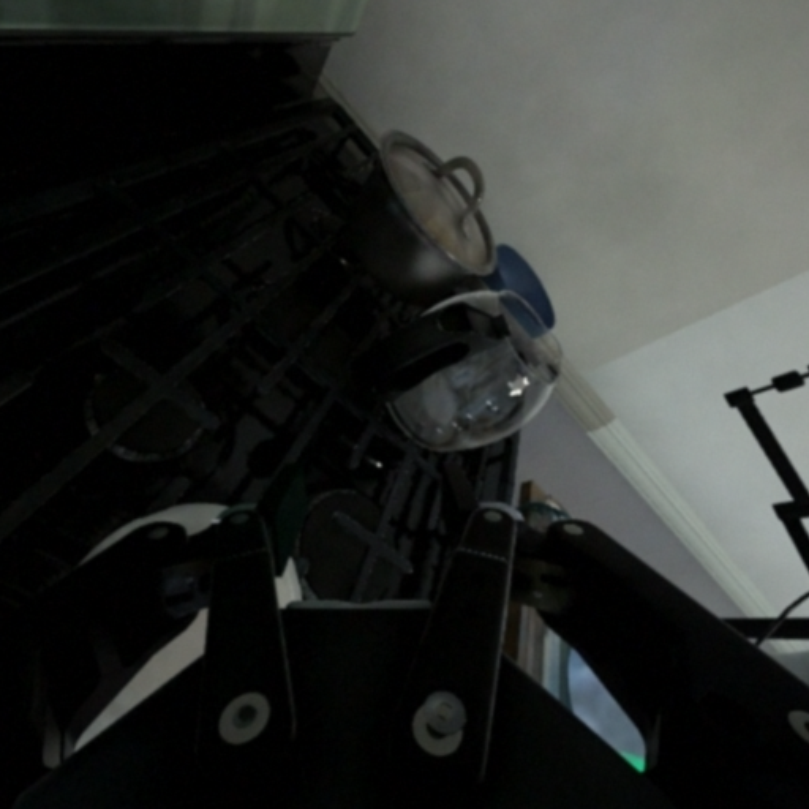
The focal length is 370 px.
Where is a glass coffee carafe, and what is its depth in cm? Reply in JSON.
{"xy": [441, 361], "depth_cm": 32.0}
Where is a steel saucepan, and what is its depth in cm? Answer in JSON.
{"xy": [368, 228], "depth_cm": 42.0}
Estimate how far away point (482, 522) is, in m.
0.097
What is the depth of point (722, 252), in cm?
62.0
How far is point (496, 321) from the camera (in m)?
0.305
